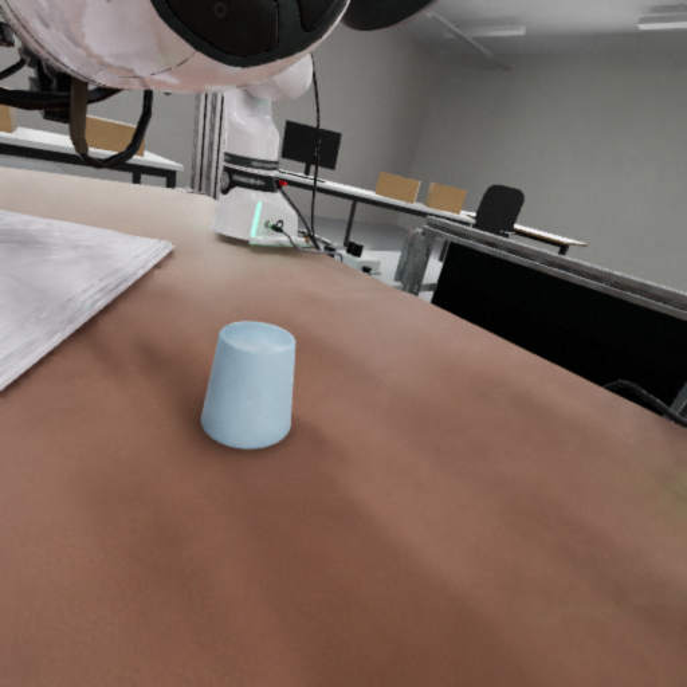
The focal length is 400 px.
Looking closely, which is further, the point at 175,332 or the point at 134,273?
the point at 134,273

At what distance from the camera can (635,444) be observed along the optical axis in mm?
459

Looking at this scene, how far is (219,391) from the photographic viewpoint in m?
0.303

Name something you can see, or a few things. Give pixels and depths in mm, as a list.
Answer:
- cup [228,417]: 305 mm

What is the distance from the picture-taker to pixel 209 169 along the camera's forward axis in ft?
4.723

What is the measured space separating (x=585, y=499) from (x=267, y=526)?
27.5cm

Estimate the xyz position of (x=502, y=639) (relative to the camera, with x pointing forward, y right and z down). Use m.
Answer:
(0.223, 0.088, 0.164)

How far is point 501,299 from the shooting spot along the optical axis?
1053mm

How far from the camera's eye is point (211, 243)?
2.828ft

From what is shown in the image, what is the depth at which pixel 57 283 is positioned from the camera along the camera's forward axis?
0.485 metres

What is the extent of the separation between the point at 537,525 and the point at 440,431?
0.380ft

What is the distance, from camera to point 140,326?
0.458 meters

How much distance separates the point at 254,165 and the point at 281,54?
0.785 meters

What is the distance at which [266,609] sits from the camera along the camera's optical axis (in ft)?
0.689

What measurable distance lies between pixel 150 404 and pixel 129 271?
0.310 m

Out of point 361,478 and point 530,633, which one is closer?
point 530,633

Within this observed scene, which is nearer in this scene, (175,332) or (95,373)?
(95,373)

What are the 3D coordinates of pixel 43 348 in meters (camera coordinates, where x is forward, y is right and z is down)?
(0.362, -0.269, 0.004)
